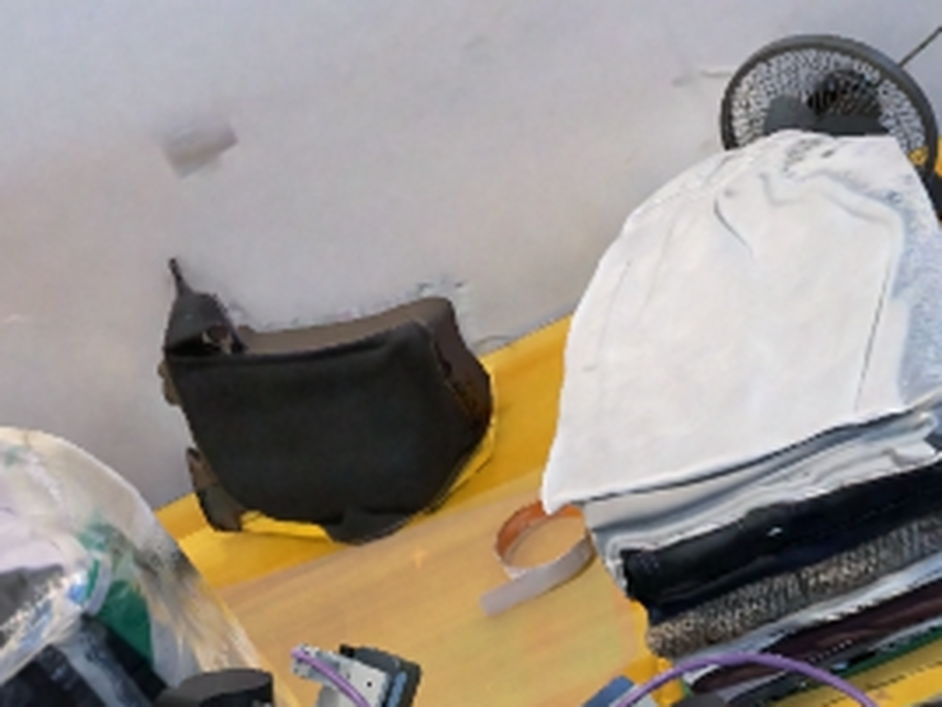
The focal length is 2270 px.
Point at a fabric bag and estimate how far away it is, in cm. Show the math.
Pixel: (327, 428)
Endpoints: (165, 392), (489, 424)
Size in pixels = √((489 − 165)² + (424 − 392)²) = 326 px
True size ≈ 26.3 cm
Depth = focal length × true size ÷ size in pixels = 2270 × 26.3 ÷ 326 = 183.1 cm
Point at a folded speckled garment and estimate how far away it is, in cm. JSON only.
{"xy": [688, 635], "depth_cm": 144.6}
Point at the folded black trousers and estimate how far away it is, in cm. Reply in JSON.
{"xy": [719, 544], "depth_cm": 140.1}
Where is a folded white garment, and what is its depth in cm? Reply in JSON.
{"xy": [733, 285], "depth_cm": 149.4}
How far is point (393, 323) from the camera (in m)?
1.768
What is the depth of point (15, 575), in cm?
140.7
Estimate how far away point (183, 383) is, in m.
1.822
